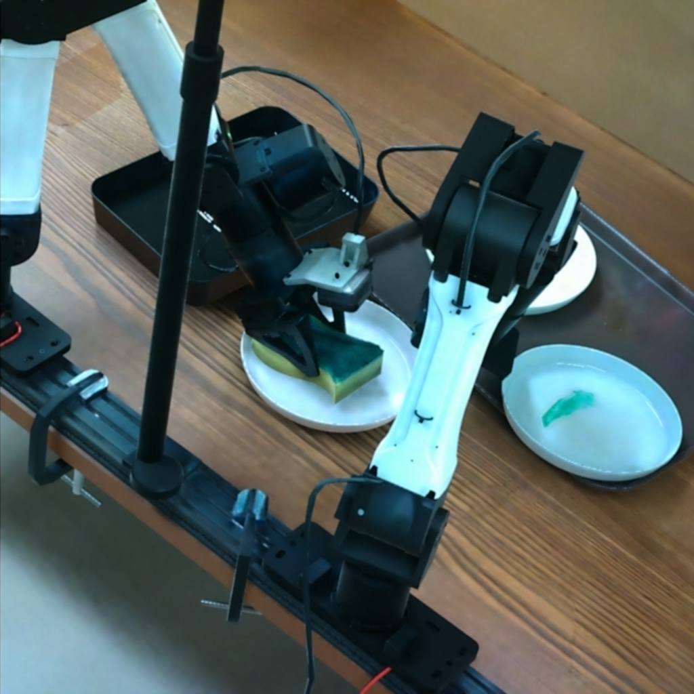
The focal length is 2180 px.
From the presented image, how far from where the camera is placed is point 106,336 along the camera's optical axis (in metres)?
2.148

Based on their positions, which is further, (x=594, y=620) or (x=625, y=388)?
(x=625, y=388)

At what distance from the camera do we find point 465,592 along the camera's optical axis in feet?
6.503

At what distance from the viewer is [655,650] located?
6.450 feet

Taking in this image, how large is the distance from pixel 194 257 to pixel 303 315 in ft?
0.680

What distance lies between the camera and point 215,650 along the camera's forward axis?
2823mm

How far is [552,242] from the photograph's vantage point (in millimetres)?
1920

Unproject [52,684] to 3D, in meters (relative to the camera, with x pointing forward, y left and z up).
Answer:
(2.746, 0.371, -0.425)

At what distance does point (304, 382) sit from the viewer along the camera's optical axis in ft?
6.992

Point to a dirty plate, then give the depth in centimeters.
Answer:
[555,387], 217.2 centimeters

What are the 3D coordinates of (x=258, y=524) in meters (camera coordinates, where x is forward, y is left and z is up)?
(1.973, 0.080, -0.161)

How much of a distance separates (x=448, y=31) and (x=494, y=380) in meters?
0.589

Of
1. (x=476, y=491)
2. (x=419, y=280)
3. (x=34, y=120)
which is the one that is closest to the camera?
(x=34, y=120)

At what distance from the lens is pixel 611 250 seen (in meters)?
2.354

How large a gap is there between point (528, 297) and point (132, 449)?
1.285 feet

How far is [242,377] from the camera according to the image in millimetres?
2136

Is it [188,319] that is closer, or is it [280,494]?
[280,494]

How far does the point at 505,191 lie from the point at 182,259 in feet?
0.903
